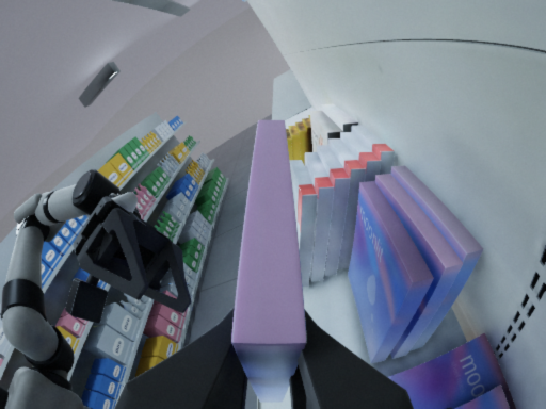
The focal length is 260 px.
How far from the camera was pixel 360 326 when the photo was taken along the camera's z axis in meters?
0.29

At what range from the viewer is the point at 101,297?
23.1 cm

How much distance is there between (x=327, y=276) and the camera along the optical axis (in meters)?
0.39

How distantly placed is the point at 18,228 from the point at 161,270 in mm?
444

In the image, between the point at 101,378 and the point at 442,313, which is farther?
the point at 101,378

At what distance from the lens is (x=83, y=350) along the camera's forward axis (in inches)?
48.02

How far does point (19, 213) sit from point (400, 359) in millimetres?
709

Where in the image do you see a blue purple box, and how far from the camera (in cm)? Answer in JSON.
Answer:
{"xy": [384, 279], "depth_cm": 20.8}

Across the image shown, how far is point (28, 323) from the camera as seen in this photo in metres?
0.22

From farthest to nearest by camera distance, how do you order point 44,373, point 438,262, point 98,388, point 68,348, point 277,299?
point 98,388 > point 68,348 > point 44,373 > point 438,262 > point 277,299

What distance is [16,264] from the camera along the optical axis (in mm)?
283

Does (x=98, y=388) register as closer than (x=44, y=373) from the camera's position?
No

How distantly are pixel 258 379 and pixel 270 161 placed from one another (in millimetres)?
100

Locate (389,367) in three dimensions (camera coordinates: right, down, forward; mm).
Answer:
(134, 188, 230)

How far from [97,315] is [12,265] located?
280 mm

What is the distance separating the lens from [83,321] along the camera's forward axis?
1155 mm

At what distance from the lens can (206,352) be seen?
0.189 feet

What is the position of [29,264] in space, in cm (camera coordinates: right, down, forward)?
(-44.5, 11.0, 30.6)
